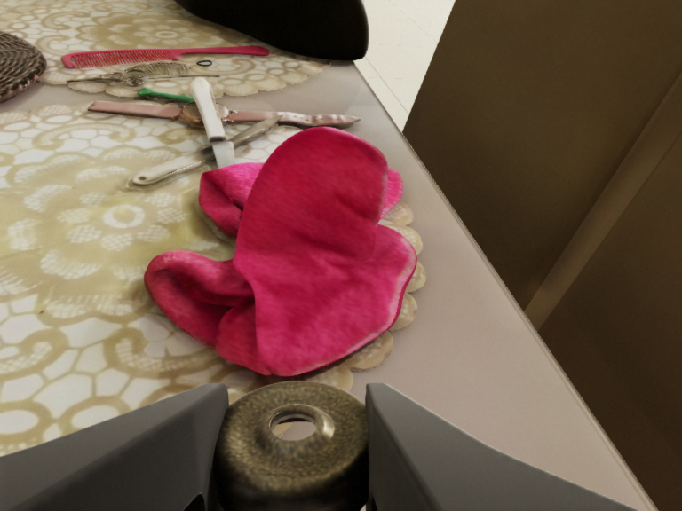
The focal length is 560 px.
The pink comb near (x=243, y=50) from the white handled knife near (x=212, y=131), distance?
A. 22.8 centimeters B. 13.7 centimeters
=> A. 22.8 centimeters
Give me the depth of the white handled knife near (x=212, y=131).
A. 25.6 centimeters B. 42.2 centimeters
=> B. 42.2 centimeters
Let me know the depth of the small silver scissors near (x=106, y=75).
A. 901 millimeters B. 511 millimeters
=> B. 511 millimeters
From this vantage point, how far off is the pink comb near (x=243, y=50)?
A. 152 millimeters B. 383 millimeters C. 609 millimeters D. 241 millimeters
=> C. 609 millimeters
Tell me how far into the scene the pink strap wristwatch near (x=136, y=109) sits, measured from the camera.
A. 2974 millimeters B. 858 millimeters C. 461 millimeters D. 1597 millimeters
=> C. 461 millimeters
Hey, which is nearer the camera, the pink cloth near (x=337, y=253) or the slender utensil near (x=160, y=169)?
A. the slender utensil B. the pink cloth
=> B. the pink cloth
